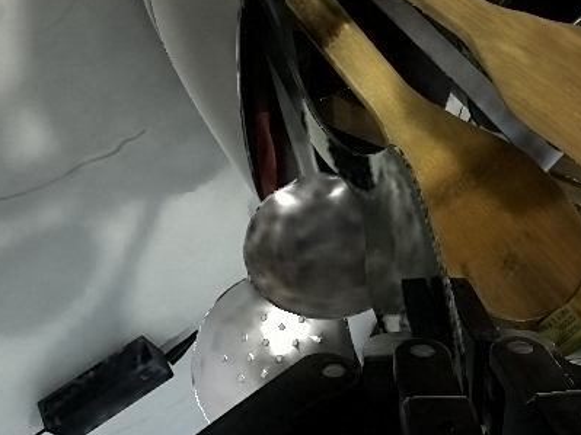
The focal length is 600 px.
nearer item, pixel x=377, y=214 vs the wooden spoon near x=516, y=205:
Pixel x=377, y=214.
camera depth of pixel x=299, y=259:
25cm.
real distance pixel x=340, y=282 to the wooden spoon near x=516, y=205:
8cm.
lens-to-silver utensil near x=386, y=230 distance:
20cm.
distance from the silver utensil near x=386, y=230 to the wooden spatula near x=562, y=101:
9cm.
